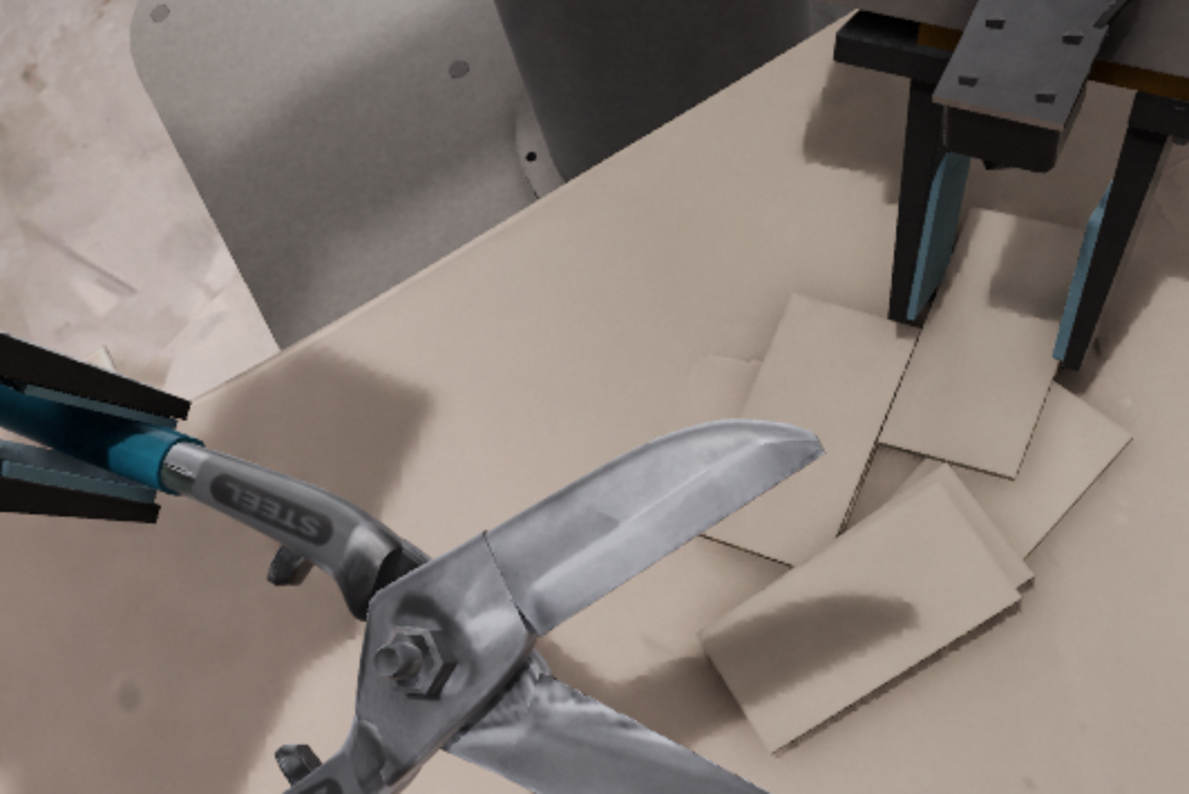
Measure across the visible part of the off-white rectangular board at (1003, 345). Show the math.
Actual size ≈ 3.7 cm
Endpoints: (927, 316), (1058, 366)
Apparent size = √((1058 - 927)² + (366 - 316)²) = 140 px
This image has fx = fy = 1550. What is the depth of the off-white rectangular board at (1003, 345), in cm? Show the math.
Distance = focal length · actual size / apparent size = 1550 · 3.7 / 140 = 41.0 cm
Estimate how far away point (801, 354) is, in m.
0.41
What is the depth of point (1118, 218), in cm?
35.5
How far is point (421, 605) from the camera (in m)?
0.30
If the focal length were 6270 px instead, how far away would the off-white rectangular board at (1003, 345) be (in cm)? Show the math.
Distance = focal length · actual size / apparent size = 6270 · 3.7 / 140 = 165.7 cm
